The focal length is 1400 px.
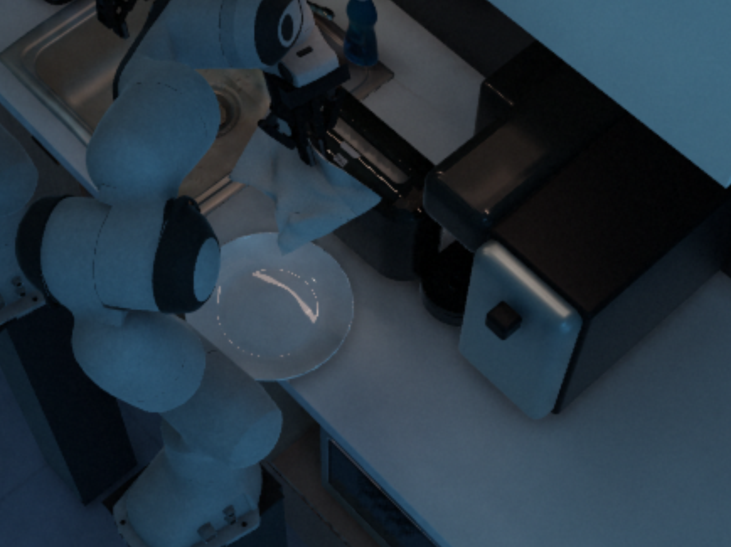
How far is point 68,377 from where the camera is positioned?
8.000 feet

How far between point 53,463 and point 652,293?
141.2cm

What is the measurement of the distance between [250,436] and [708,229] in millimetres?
706

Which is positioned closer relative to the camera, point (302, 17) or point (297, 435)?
point (302, 17)

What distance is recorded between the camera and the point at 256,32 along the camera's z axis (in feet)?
5.438

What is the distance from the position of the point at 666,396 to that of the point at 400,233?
18.15 inches

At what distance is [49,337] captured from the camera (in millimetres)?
2297

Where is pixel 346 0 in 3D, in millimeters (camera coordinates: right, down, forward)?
(-34, -473, 2448)

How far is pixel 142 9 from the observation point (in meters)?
2.502

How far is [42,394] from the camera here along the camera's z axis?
7.915ft

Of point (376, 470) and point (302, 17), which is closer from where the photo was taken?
point (302, 17)

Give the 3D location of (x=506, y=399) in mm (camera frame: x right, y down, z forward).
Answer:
(207, 186, 2074)

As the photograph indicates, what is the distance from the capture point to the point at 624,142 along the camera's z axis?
1.928 m

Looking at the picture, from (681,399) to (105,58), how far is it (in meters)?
1.171

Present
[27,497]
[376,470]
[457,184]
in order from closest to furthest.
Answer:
[457,184], [376,470], [27,497]

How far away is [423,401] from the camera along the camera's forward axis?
2070mm

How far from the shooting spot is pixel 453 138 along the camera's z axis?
2306 mm

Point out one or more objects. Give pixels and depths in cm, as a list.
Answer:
- white sheet [322, 209]: 194.1 cm
- blue dish soap bottle [359, 29]: 228.9 cm
- boxy black appliance [571, 260]: 183.4 cm
